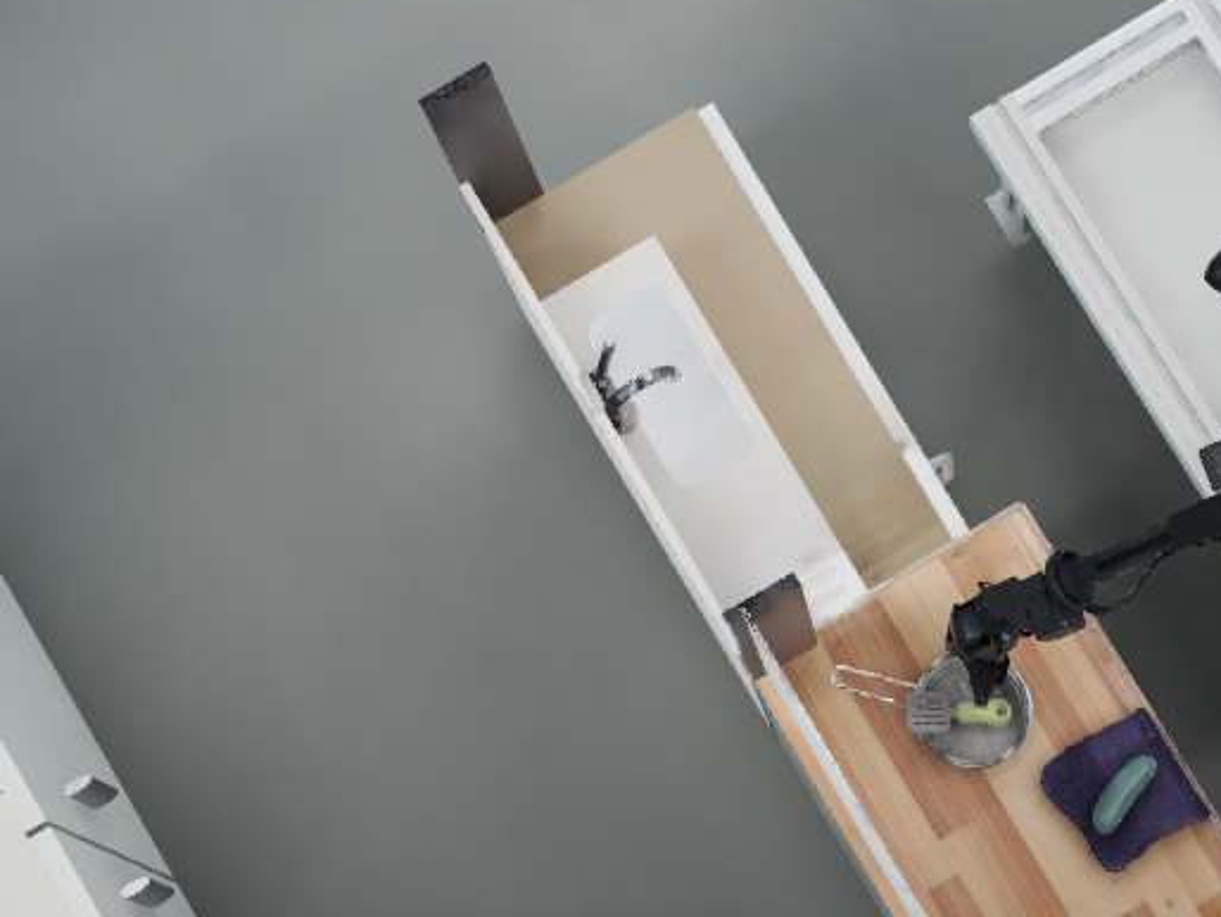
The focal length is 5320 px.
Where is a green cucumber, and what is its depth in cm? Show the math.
Position in the image: (1120, 785)
Endpoints: (1096, 828), (1147, 757)
Size in the image = √((1147 − 1096)² + (828 − 757)²) = 87 px
Physical size ≈ 7.2 cm
Depth = focal length × physical size ÷ size in the image = 5320 × 7.2 ÷ 87 = 440.3 cm
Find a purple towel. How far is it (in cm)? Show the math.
Position in the image: (1067, 773)
Endpoints: (1086, 736), (1153, 845)
Size in the image = √((1153 − 1086)² + (845 − 736)²) = 128 px
Physical size ≈ 10.4 cm
Depth = focal length × physical size ÷ size in the image = 5320 × 10.4 ÷ 128 = 432.2 cm
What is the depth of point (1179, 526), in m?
4.039
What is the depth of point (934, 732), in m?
4.343
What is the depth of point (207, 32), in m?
5.034
